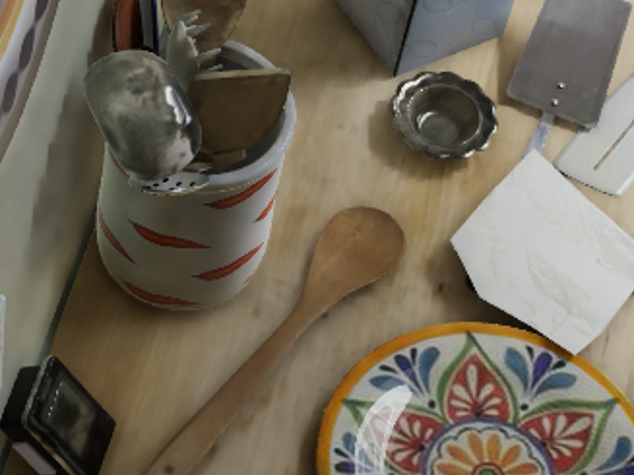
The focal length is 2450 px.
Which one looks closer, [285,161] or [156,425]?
[156,425]

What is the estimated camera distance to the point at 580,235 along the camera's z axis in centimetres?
200.2

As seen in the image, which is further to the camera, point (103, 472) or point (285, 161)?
point (285, 161)

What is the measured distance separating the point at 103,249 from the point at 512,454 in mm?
356

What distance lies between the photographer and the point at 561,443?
6.206 feet

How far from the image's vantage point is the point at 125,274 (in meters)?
1.904

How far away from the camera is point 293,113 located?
1.828m

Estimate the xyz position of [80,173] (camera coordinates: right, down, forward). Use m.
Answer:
(-0.177, -0.048, 1.837)

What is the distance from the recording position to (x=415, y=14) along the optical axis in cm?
202.5

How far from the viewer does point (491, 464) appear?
1.873m

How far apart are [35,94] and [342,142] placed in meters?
0.547

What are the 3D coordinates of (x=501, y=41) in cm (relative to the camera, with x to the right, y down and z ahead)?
(16.1, -17.1, 213.3)

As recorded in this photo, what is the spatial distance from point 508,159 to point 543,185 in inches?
2.00

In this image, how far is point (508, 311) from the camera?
194.0 cm

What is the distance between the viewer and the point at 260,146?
190.7 cm

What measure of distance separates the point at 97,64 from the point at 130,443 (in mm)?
330

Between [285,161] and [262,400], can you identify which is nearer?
[262,400]
